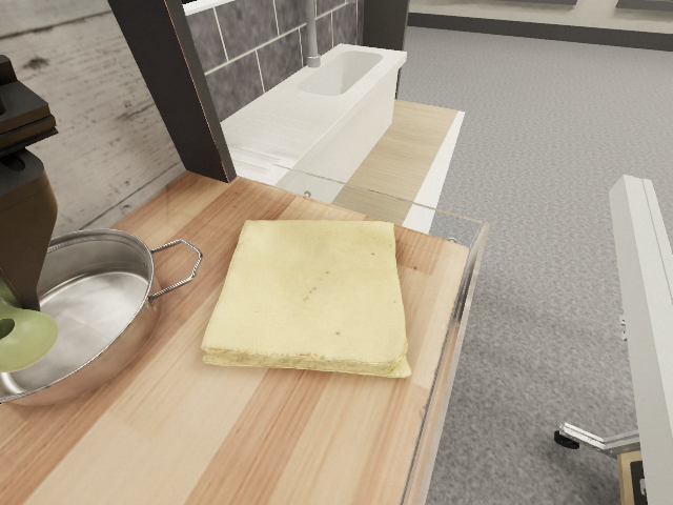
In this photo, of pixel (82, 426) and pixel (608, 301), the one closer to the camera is pixel (82, 426).
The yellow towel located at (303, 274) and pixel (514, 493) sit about 70.8 centimetres from each other.
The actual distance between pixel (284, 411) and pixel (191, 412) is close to 4.4 centimetres.
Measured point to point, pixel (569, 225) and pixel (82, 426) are 131.5 centimetres apart.
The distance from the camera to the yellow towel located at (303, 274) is 18.3 centimetres.
